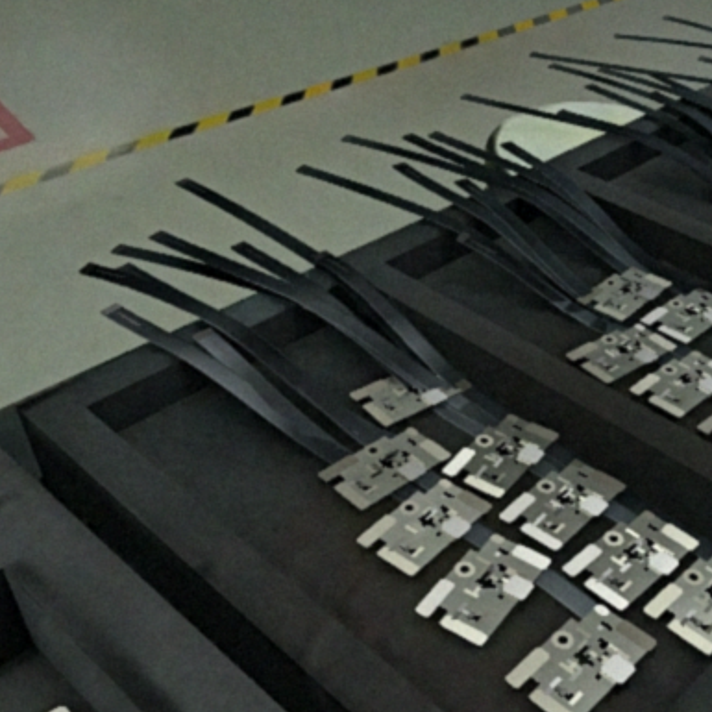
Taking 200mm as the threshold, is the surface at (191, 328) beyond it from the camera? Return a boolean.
true
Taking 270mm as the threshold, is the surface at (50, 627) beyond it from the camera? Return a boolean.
false
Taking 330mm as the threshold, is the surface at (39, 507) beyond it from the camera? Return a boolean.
false
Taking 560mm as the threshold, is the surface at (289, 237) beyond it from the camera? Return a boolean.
false
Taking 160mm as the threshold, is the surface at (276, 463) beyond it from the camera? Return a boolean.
true
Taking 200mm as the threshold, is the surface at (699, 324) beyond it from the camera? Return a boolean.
true
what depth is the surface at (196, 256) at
357mm
